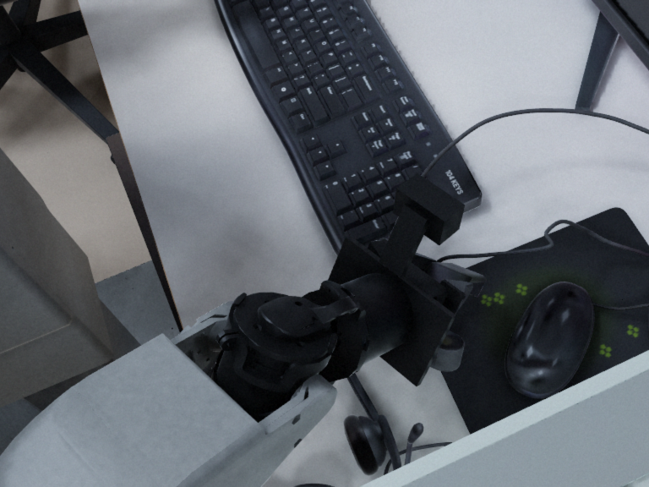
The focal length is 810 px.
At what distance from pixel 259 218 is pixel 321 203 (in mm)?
66

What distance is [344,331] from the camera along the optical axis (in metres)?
0.529

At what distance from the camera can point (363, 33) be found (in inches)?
34.52

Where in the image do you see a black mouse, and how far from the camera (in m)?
(540, 330), 0.662 m

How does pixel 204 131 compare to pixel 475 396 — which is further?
pixel 204 131

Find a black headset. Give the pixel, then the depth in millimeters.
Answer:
(379, 440), 635 millimeters

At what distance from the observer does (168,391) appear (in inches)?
17.43

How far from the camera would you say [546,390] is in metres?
0.655

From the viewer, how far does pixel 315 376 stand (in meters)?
0.479

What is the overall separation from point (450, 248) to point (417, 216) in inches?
8.95

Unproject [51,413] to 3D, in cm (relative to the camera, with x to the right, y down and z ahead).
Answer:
(-14.3, 8.9, 42.8)

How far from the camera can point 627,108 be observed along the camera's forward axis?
2.631ft

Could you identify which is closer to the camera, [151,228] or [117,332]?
[151,228]

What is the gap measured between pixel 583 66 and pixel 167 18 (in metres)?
0.485

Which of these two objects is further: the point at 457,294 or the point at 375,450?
the point at 375,450

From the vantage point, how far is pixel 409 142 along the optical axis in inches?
31.53

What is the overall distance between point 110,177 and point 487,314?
1302mm

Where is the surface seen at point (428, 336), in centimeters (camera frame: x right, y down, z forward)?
(7.4, 6.6, 56.7)

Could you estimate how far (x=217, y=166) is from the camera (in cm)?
84.7
